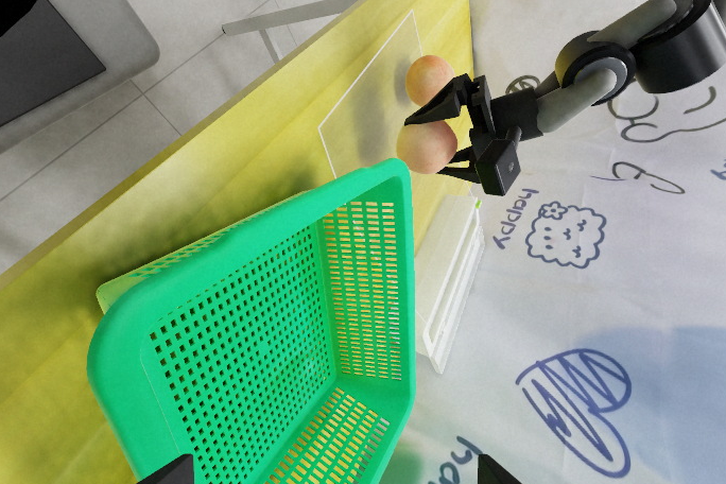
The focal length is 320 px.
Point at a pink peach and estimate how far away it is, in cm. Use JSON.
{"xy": [435, 153], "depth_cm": 38.5}
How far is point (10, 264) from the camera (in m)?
0.68
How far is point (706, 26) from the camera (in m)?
0.25
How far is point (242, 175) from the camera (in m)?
0.28
